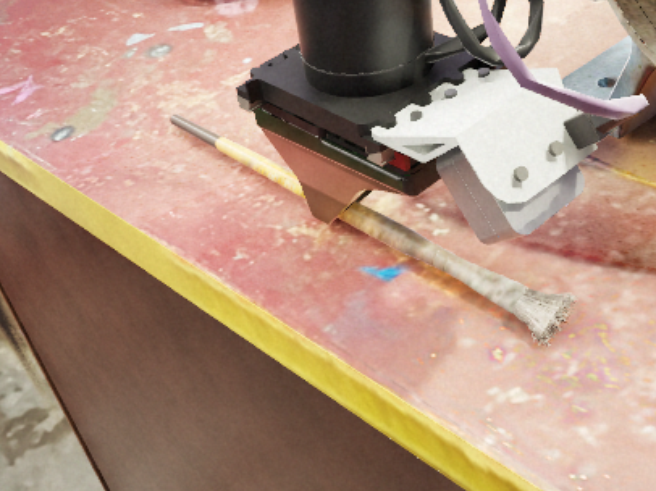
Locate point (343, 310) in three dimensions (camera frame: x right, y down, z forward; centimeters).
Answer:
(0.7, 3.1, 43.0)

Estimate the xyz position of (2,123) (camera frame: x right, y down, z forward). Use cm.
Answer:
(-22.2, -8.3, 62.0)

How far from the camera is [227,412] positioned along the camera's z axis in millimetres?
792

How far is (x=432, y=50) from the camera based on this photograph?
0.375 metres

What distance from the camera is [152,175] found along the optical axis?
0.544 meters

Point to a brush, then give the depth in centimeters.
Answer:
(546, 310), 39.5 centimeters

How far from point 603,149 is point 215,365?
0.378 m

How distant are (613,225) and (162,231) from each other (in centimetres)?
23.8

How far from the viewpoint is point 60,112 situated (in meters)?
0.620

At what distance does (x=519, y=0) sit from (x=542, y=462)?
0.397m

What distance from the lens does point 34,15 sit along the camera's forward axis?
2.468 ft

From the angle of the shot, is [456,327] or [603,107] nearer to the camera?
[603,107]

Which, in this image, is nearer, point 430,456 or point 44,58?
point 430,456

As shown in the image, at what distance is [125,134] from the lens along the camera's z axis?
1.919 feet

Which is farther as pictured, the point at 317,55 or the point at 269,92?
the point at 269,92

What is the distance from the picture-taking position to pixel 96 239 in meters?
0.792

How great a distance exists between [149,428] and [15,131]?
0.520 metres

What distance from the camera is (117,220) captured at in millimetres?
520
